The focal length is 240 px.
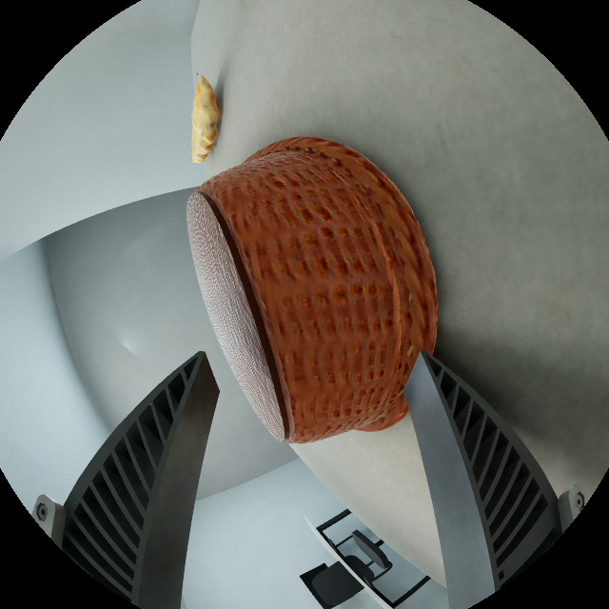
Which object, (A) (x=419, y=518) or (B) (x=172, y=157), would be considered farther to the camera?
(B) (x=172, y=157)

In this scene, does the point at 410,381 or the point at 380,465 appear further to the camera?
the point at 380,465

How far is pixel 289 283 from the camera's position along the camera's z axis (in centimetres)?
7.9

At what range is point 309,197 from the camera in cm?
8.8

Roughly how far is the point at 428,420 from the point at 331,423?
0.158 feet

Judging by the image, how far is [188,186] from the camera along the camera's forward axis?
1535 mm

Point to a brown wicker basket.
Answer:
(340,351)

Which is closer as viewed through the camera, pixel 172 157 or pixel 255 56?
pixel 255 56

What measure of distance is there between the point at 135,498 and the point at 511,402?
12.8 centimetres

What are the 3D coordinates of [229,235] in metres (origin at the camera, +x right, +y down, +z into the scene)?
(-0.029, -0.027, 0.087)

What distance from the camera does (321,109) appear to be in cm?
10.2

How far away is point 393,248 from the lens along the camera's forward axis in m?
0.086

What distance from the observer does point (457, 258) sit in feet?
0.241

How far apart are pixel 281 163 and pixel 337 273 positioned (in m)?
0.071

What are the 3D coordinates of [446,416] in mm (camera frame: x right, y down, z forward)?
(45, 35, 60)

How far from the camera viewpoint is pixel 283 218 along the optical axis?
0.083 meters

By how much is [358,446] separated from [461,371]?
0.145 m

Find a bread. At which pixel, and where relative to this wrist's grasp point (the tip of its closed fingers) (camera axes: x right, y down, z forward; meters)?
(207,117), offset (-0.132, -0.278, 0.136)

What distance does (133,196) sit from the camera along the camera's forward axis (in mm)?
1293
